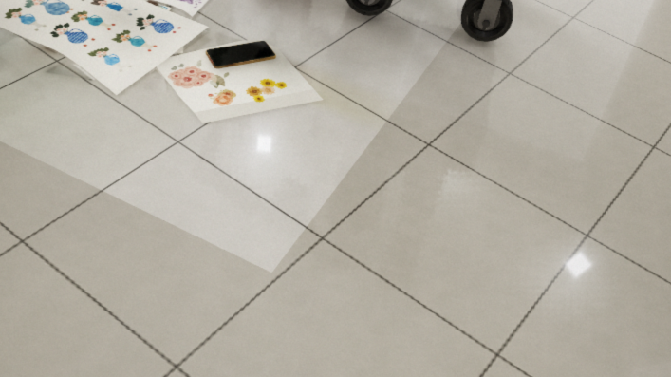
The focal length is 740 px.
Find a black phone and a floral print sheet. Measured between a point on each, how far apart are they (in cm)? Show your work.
Black phone: pixel (220, 58), depth ≈ 185.6 cm
Floral print sheet: pixel (208, 98), depth ≈ 176.1 cm
Difference in the image plane ≈ 11.9 cm
Depth difference = 185.6 − 176.1 = 9.5 cm
Total distance = √(difference in the image plane² + depth difference²) = √(11.9² + 9.5²) = 15.2 cm
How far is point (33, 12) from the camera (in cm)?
191.1
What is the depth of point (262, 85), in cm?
181.7
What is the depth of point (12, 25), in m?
1.865
